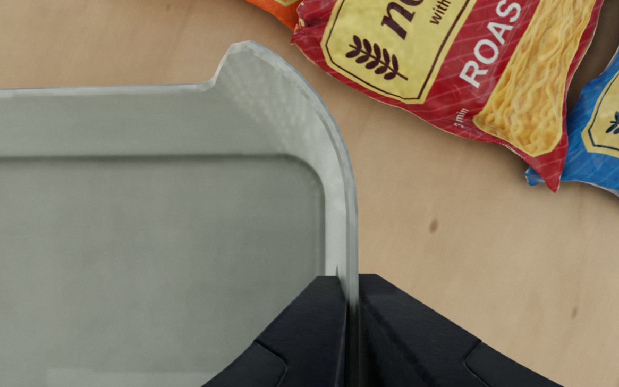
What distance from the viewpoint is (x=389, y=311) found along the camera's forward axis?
8.1 cm

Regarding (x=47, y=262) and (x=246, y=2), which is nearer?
(x=47, y=262)

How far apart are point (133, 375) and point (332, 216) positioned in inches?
3.57

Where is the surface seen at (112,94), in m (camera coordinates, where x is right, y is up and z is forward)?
(-0.042, 0.021, 0.122)

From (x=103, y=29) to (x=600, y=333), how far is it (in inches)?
10.18

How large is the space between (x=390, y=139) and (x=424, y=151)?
0.053 ft

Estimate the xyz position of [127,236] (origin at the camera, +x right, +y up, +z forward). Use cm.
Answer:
(-5.6, -1.3, 17.6)

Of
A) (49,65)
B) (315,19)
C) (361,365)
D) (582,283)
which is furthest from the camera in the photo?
(49,65)

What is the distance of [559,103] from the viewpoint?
22.1cm

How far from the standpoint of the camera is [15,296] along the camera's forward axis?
179mm

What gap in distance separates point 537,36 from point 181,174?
14.1cm

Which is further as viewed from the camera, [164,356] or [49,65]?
[49,65]

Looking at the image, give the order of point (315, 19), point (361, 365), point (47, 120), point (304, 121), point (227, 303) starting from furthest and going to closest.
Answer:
1. point (315, 19)
2. point (227, 303)
3. point (47, 120)
4. point (304, 121)
5. point (361, 365)

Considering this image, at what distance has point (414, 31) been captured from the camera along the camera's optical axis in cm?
21.1

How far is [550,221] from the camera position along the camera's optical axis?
247mm

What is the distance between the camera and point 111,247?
6.94 inches

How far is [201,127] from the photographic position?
0.476 feet

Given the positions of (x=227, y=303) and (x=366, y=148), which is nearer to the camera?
(x=227, y=303)

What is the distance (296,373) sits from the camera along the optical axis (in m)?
0.06

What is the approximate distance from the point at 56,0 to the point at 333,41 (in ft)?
0.46

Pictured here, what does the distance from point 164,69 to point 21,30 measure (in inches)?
2.84

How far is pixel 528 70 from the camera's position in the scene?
0.22 m

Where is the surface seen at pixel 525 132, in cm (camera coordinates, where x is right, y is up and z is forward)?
(8.4, 2.4, 22.3)
